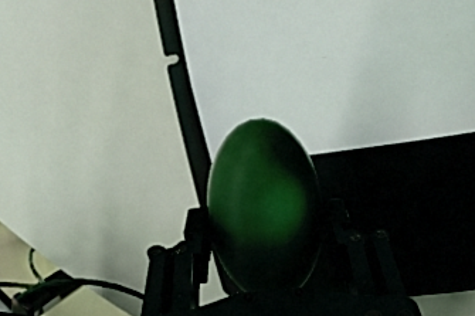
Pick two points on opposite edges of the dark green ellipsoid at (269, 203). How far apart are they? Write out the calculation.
Actual size: about 4.7 cm
Edge pixels: (208, 209), (321, 199)
Size in pixels = sqrt((321 - 208)^2 + (209 - 199)^2) = 113 px
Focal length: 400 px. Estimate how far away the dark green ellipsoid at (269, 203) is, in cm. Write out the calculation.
Distance from the camera = focal length * actual size / size in pixels = 400 * 4.7 / 113 = 16.6 cm
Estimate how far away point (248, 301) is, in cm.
11.9
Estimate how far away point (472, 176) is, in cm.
21.7
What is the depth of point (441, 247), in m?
0.231
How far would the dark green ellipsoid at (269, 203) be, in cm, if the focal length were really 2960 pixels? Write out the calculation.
Distance from the camera = focal length * actual size / size in pixels = 2960 * 4.7 / 113 = 123.1 cm
